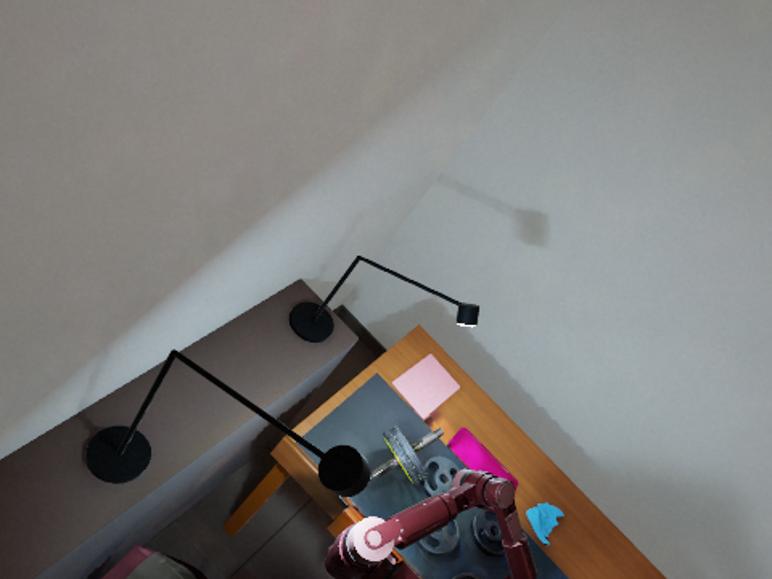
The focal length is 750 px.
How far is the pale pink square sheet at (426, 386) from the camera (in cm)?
239.7
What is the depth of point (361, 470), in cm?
132.2
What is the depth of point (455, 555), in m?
2.104
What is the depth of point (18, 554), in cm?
155.1
